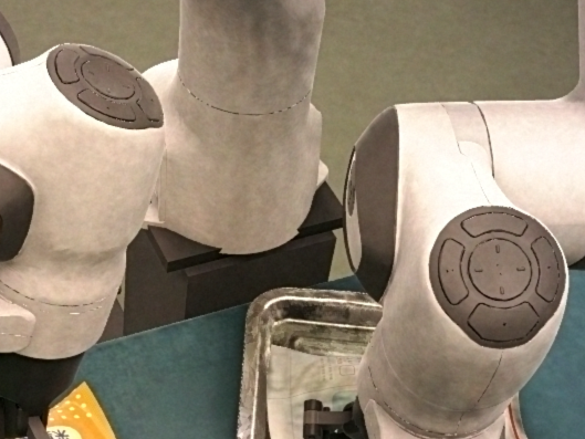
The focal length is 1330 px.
Weighing the surface at (399, 292) against the surface at (279, 197) for camera distance, the nearer is the surface at (399, 292).
From the lens, the surface at (481, 366) is about 0.67 m away.
In this image, the depth of the surface at (491, 338) is roughly 0.66 m.
The direct distance between the surface at (399, 292) and the surface at (279, 197) works out to 0.42 m.
From the viewpoint of this photo, the surface at (469, 187) is 0.70 m away.
From the viewpoint of this photo, the surface at (32, 267) is 0.75 m away.
The photo places the surface at (501, 401) at a depth of 0.72 m.
